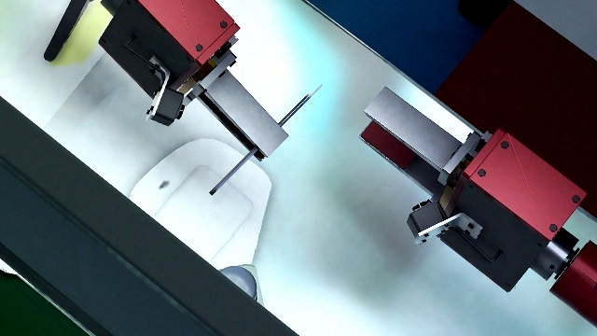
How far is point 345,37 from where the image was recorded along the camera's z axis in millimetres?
1298

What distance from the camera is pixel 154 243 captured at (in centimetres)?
54.7

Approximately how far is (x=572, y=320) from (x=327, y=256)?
0.223 meters

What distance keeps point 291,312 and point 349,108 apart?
0.198m

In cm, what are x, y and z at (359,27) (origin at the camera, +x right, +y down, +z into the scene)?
(9.3, -21.3, 210.8)

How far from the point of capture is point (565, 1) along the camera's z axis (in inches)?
23.32

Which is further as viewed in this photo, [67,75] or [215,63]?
[67,75]

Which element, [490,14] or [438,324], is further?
[490,14]

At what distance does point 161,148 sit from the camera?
1.261 metres

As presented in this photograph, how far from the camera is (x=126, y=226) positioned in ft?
1.800

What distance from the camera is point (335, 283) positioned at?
1.229 m

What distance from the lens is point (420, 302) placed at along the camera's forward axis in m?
1.226

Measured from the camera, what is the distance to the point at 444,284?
123.1cm

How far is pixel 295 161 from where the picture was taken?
49.66 inches

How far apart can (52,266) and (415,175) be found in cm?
29.1

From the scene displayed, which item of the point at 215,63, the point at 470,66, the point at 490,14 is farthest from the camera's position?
the point at 490,14

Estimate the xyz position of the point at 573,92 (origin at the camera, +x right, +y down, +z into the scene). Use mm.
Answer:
(342, -94, 1728)

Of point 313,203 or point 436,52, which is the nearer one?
point 313,203

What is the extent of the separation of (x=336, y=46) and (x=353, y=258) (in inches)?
8.00

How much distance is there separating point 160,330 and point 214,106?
1.182ft

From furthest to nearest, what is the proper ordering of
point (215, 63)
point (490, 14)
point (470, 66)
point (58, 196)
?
point (490, 14), point (470, 66), point (215, 63), point (58, 196)

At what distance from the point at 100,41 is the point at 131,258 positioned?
0.605m

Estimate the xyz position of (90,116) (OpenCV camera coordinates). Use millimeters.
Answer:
(-191, -47, 1268)
